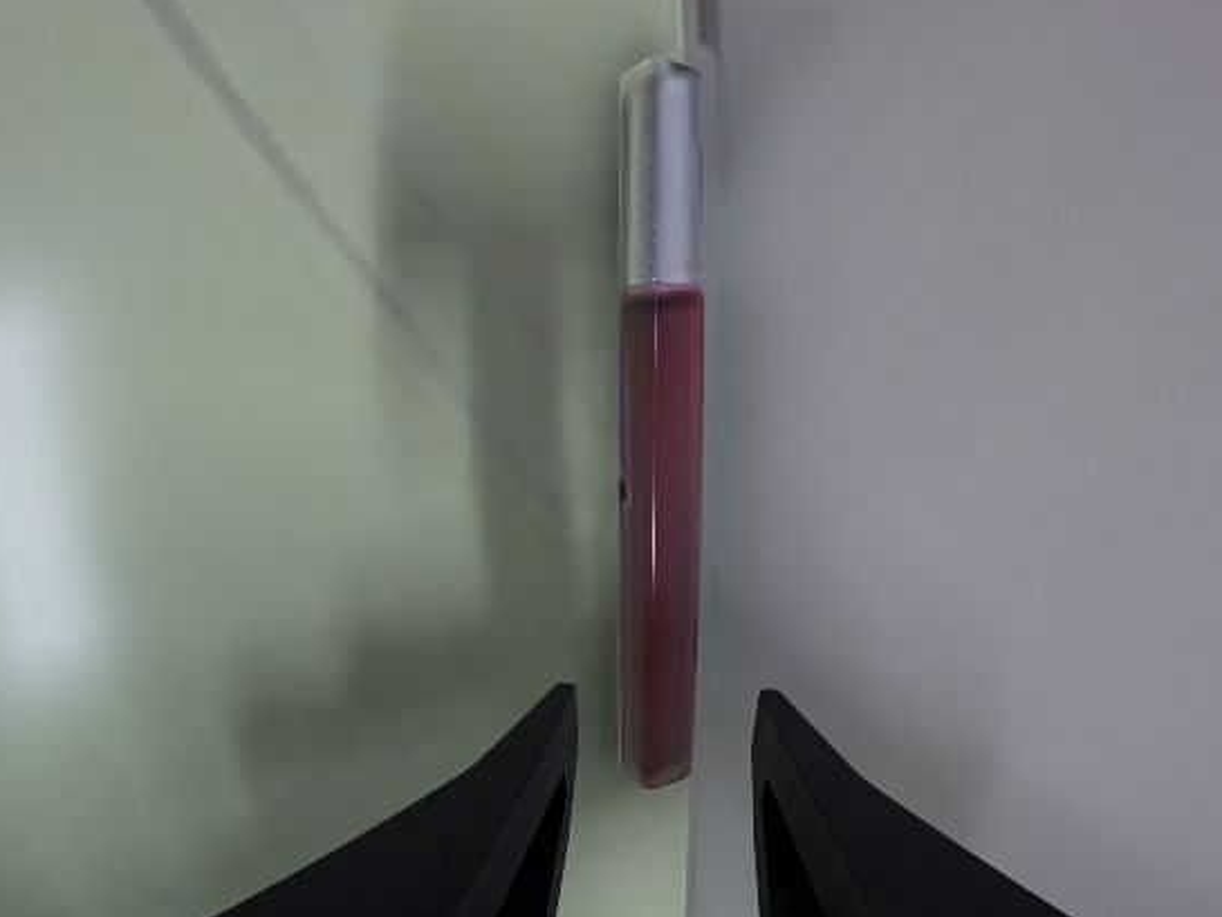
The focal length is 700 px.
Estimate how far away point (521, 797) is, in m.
0.069
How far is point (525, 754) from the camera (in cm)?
7.9
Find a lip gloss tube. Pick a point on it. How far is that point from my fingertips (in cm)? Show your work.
Where the fingertips would meet: at (666, 715), depth ~ 10.9 cm
Lip gloss tube: at (660, 359), depth ~ 11.4 cm
Ahead = object depth - fingertip depth = 11.4 - 10.9 = 0.5 cm
Right of the fingertips ~ -0.1 cm
Down from the fingertips ~ -5.8 cm
Straight-line distance = sqrt(ahead**2 + right**2 + down**2) = sqrt(0.5**2 + (-0.1)**2 + (-5.8)**2) = 5.8 cm
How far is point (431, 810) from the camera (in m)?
0.063
